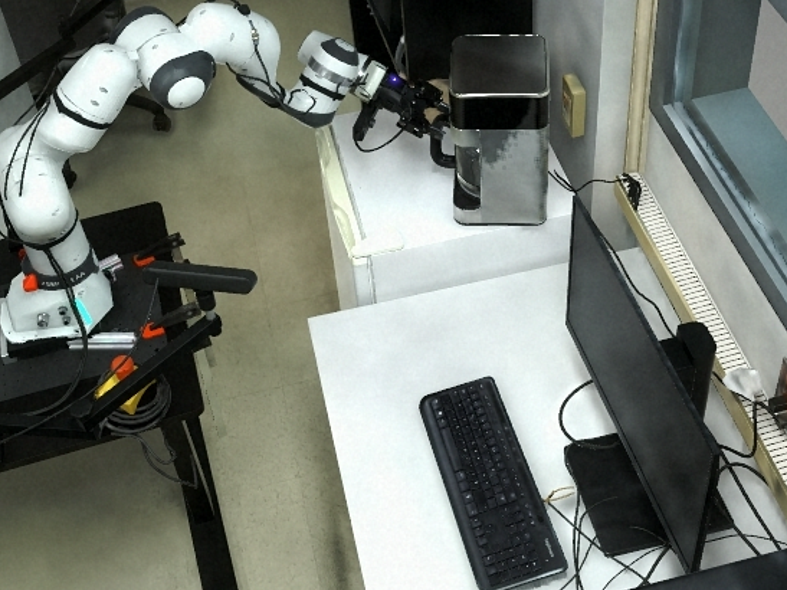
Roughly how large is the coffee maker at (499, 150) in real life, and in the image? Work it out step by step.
True span ≈ 40.8 cm
Endpoints: (499, 34), (499, 225)
Span in the image = 225 - 34 = 191 px
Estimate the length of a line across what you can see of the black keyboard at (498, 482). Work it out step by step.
True span ≈ 16.0 cm
Endpoints: (449, 499), (530, 471)
Span in the image = sqrt((530 - 449)^2 + (499 - 471)^2) = 86 px
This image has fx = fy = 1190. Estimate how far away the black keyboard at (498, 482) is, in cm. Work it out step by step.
Depth = focal length * true span / span in the image = 1190 * 16.0 / 86 = 221.4 cm
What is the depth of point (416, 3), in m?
2.72
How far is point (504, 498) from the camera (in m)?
2.18
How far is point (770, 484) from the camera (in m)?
2.10
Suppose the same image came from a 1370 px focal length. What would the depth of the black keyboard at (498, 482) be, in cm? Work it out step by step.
Depth = focal length * true span / span in the image = 1370 * 16.0 / 86 = 254.9 cm
